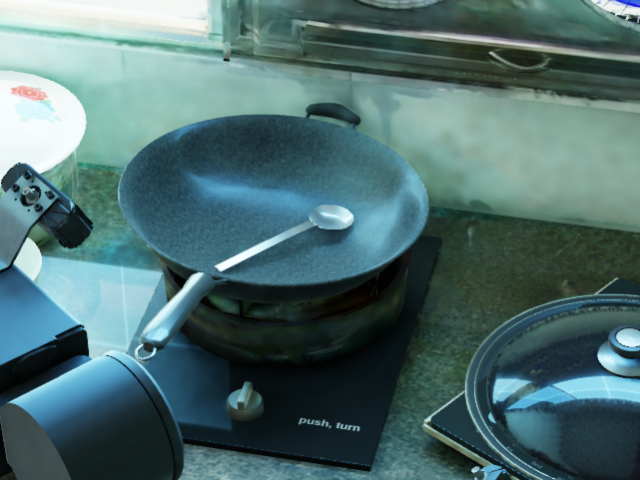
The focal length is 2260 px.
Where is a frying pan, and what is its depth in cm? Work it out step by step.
Location: (216, 201)
Edge pixels: (149, 249), (405, 160)
Size in pixels = sqrt((405 - 149)^2 + (249 - 160)^2) = 271 px
Real size ≈ 33.9 cm
Depth = focal length * real size / size in pixels = 2260 * 33.9 / 271 = 282.7 cm
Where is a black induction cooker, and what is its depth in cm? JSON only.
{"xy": [474, 447], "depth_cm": 249.9}
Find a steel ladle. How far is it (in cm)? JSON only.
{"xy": [339, 221], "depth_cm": 276.2}
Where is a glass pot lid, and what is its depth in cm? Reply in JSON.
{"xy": [576, 425], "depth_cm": 247.8}
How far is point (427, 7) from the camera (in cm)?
278.3
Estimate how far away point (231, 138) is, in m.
2.809
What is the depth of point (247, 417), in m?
2.581
